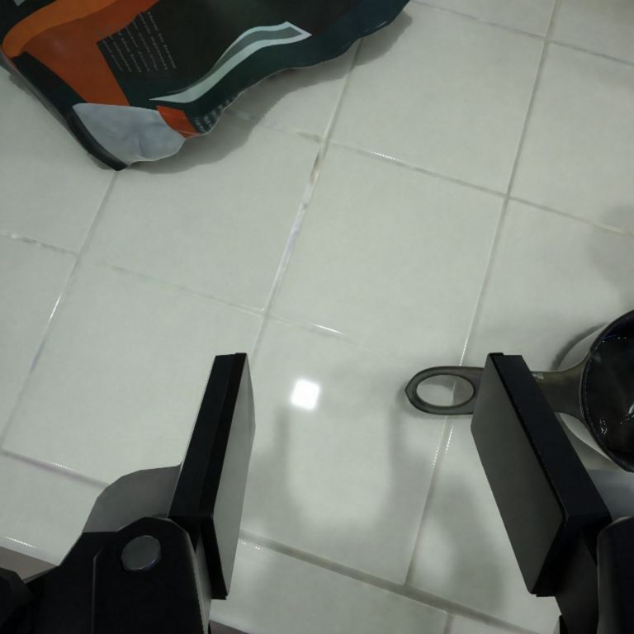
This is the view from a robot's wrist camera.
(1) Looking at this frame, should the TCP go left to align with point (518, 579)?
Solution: No.
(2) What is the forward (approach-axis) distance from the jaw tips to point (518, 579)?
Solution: Around 5.9 centimetres.
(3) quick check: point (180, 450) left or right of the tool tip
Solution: Left.
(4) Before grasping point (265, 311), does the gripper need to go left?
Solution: Yes.
